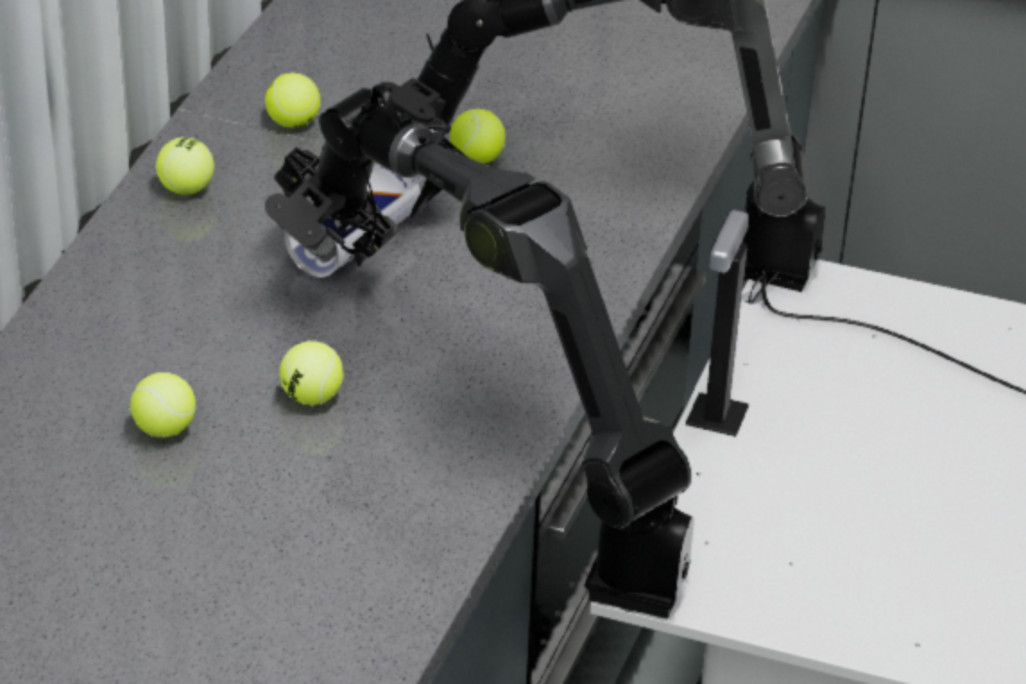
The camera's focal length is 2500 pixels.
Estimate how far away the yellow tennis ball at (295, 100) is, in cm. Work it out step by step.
Actual size: about 6.7 cm
Edges: (265, 100), (320, 100)
Apparent size = 320 - 265 = 55 px
Depth = focal length * actual size / apparent size = 2500 * 6.7 / 55 = 304.5 cm
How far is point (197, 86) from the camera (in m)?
3.15
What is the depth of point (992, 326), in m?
2.98
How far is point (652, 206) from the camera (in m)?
2.98
